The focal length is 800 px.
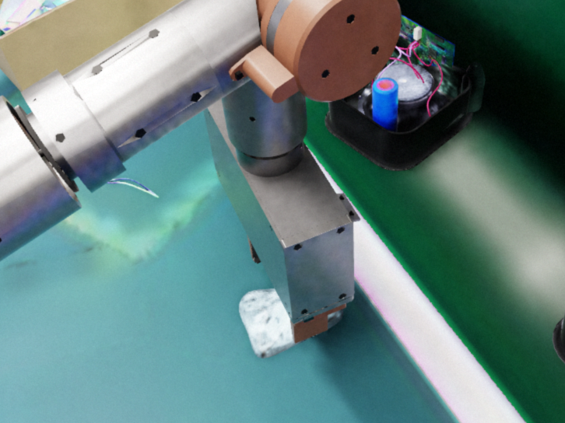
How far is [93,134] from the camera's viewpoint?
0.326 meters

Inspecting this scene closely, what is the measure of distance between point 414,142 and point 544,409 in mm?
257

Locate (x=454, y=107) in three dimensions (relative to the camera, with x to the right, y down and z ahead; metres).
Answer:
(0.158, -0.095, 0.731)

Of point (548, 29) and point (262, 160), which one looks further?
point (548, 29)

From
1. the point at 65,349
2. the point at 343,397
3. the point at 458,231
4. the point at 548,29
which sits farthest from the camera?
the point at 548,29

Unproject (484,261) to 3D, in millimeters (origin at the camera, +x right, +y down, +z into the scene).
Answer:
(168, 42, 665)

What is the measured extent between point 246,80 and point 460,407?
13.13 inches

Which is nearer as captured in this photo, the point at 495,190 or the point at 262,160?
the point at 262,160

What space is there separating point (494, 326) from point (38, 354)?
14.20 inches

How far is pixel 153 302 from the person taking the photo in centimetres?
66.1

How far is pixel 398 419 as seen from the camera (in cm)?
58.1

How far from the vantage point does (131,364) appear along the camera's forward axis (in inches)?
24.64

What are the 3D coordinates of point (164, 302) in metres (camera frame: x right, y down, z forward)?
(-0.097, 0.075, 0.661)

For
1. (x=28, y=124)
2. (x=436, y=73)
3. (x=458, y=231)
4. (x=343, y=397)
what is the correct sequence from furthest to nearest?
(x=436, y=73), (x=458, y=231), (x=343, y=397), (x=28, y=124)

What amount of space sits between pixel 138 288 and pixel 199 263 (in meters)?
0.056

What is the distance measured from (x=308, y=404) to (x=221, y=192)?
0.739ft

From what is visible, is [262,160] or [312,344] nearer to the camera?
[262,160]

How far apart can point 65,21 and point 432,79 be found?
0.370 metres

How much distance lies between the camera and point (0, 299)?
0.674 metres

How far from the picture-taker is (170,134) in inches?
30.91

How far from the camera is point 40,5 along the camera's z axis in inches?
34.87

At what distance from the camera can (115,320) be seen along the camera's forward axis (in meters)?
0.653

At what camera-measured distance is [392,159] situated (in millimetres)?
730
